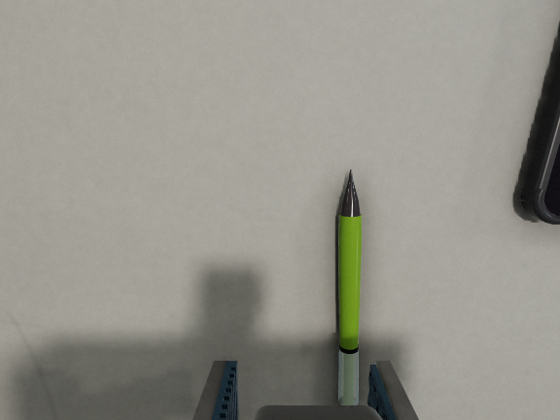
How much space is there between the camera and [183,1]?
0.15 metres

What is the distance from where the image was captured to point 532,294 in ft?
0.58

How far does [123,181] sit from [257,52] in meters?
0.08

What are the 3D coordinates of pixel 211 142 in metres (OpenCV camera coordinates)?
(-0.029, -0.028, 0.166)

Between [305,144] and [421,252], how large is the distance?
70 millimetres

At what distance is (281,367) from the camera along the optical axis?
0.19 m

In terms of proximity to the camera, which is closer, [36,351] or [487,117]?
[487,117]

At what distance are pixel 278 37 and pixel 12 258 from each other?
0.15 m

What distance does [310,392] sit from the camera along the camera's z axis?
191mm

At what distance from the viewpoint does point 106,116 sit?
0.540 ft

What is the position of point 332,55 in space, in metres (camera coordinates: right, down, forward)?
(0.021, -0.062, 0.158)

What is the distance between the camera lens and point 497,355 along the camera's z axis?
0.607 ft

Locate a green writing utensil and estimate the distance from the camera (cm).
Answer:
(346, 327), 17.4 cm

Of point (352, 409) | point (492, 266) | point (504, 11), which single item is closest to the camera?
point (352, 409)

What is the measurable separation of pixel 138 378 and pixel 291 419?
0.489 feet

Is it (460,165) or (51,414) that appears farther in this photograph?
(51,414)

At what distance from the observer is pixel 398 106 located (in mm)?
162

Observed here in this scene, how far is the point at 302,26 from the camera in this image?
0.511 feet
